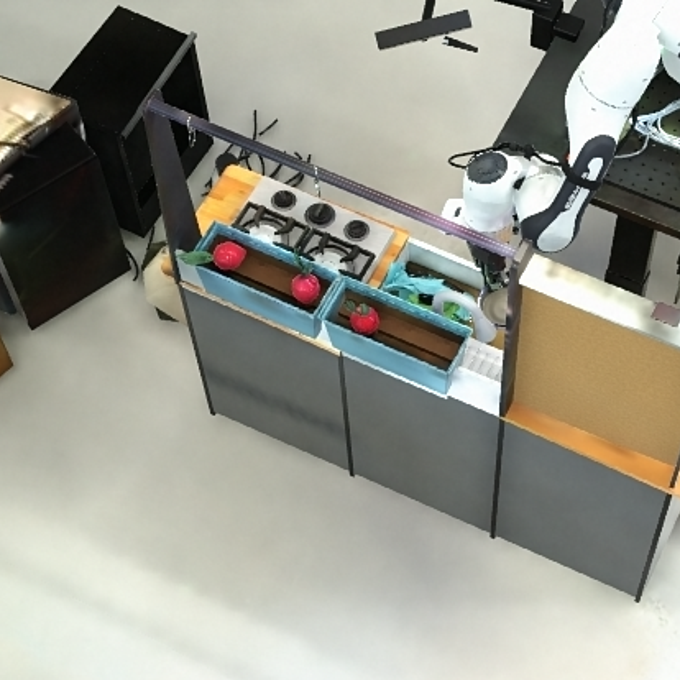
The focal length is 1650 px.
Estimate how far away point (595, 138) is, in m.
2.655
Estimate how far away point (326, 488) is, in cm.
358.0
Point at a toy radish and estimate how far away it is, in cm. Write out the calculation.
Location: (225, 255)
Opposite edges: (176, 255), (244, 255)
Size in the image = 244 - 176 = 68 px
Real size ~ 12.4 cm
Distance from the camera = focal length * real size / size in the image = 1650 * 12.4 / 68 = 300.9 cm
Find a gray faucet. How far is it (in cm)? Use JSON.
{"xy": [485, 330], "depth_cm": 293.3}
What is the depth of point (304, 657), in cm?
339.9
